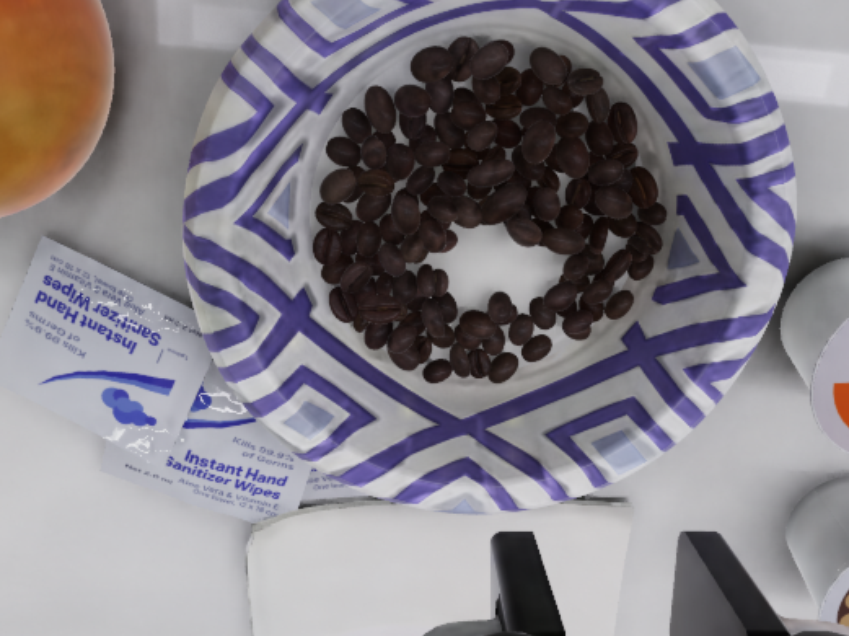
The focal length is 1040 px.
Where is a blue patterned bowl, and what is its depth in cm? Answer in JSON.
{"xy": [515, 406], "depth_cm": 30.6}
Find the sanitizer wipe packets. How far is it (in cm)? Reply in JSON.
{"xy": [124, 382], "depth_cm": 30.0}
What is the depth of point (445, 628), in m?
0.139
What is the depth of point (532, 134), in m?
0.269
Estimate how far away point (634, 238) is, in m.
0.290
